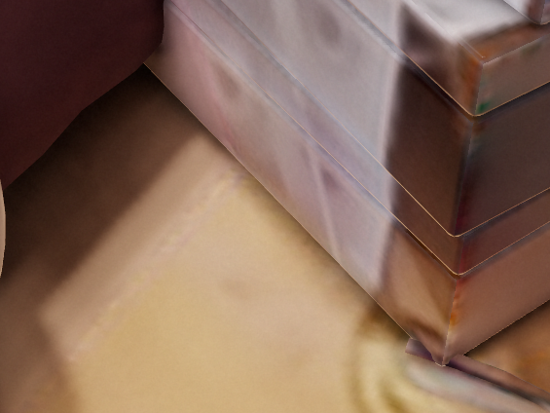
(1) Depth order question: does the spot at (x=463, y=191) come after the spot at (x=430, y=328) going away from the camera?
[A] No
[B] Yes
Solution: [A] No
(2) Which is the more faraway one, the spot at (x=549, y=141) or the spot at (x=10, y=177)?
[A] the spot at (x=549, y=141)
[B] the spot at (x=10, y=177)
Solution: [B] the spot at (x=10, y=177)
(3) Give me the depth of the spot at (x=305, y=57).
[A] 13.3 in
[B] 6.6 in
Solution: [B] 6.6 in
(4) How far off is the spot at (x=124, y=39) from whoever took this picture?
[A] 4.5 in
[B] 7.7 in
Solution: [B] 7.7 in
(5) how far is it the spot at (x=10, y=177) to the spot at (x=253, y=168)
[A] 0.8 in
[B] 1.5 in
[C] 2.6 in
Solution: [B] 1.5 in
